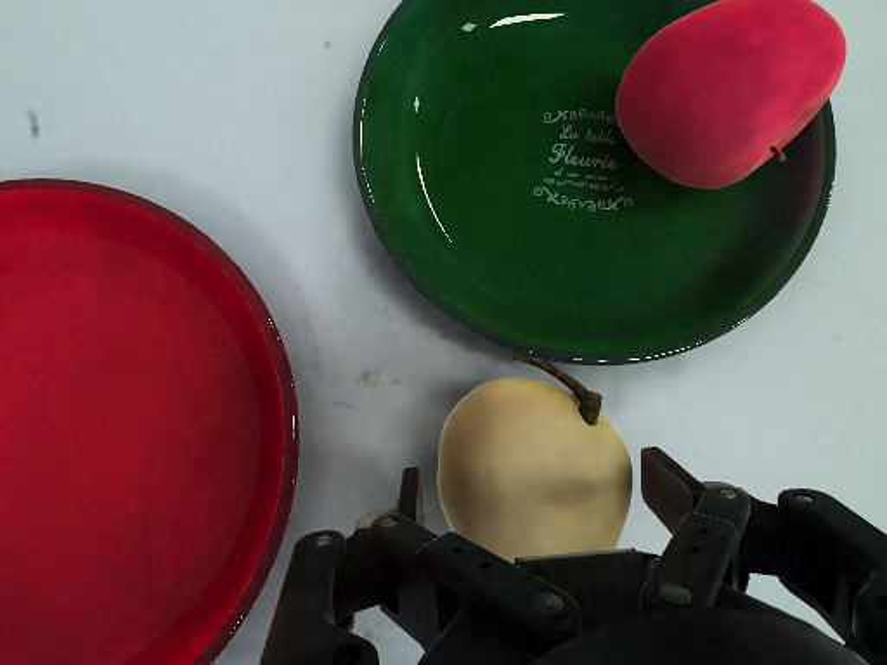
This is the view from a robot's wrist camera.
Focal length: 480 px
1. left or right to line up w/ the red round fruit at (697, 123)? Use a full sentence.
The side of the gripper that the red round fruit at (697, 123) is on is the right.
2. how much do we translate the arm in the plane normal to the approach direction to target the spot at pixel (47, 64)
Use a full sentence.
Before approaching the spot at pixel (47, 64), the arm must first move 25.4 cm to the left and 19.4 cm up.
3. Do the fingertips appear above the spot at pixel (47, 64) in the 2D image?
No.
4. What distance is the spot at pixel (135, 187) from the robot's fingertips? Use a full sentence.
From the fingertips, the distance to the spot at pixel (135, 187) comes to 24.6 cm.
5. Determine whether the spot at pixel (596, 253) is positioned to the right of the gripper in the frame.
yes
